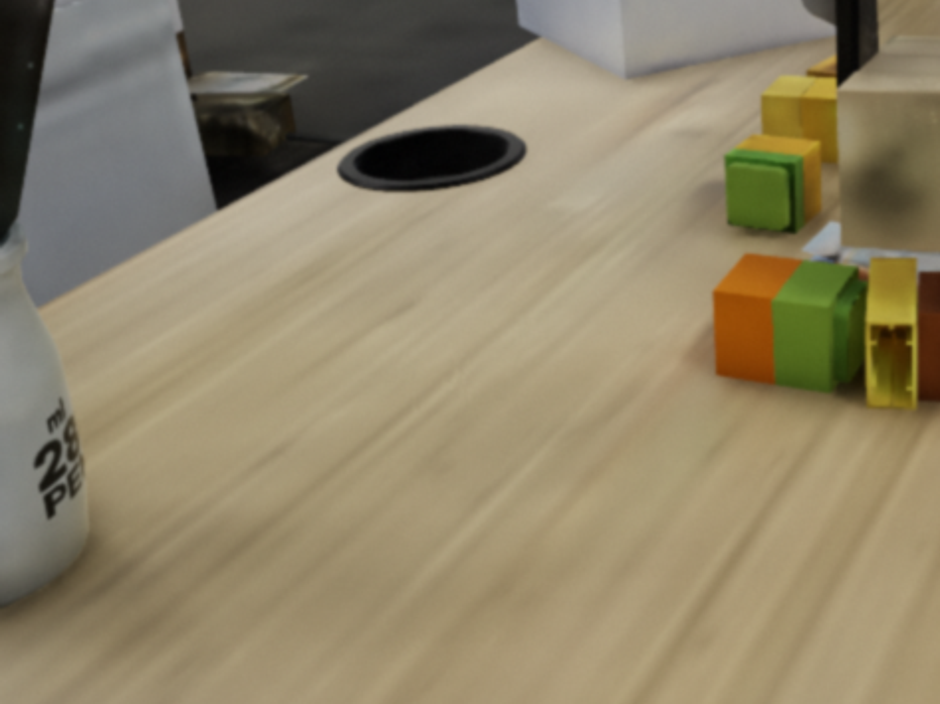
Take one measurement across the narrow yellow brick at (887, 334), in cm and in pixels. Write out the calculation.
True size ≈ 1.5 cm
Edges: (867, 334), (915, 334)
Apparent size = 915 - 867 = 48 px
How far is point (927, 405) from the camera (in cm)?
46.2
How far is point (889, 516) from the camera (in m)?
0.41
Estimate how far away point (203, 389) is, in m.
0.51
